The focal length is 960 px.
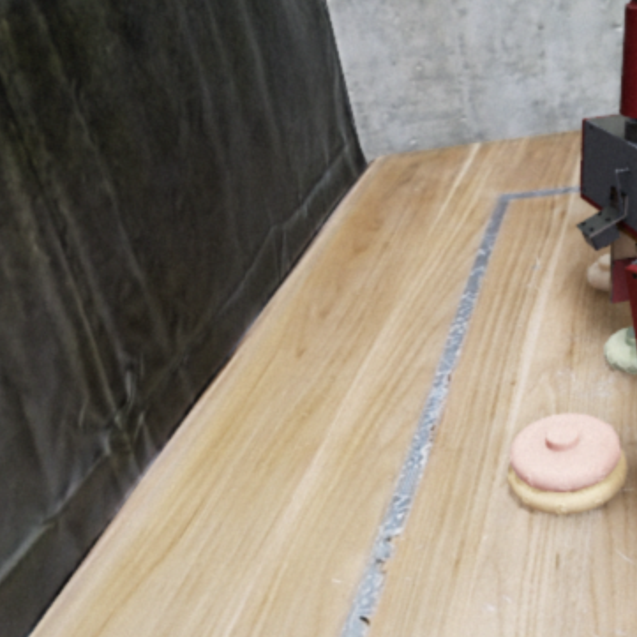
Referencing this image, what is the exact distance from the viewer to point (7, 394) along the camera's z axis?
75.4 centimetres

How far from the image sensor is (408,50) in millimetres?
1466

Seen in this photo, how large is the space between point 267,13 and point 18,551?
746 millimetres

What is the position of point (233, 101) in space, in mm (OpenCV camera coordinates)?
(-96, -250, 1126)

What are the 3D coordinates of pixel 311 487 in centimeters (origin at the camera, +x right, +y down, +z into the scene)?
(-0.5, 14.7, 83.2)

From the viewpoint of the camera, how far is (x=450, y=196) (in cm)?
132.5

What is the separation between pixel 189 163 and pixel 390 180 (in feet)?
1.593

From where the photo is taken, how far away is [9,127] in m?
0.765

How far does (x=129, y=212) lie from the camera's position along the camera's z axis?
915 millimetres

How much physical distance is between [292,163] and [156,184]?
35.5cm

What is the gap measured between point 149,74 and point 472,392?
43.7cm

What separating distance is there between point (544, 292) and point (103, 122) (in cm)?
48.0

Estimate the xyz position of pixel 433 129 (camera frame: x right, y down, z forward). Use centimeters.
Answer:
(18.2, -29.8, 151.7)

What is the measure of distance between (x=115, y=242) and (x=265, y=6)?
47.3cm

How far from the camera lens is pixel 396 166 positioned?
1.487m

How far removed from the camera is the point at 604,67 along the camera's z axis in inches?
54.32

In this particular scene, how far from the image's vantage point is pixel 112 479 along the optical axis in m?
0.878

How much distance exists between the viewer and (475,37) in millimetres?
1422
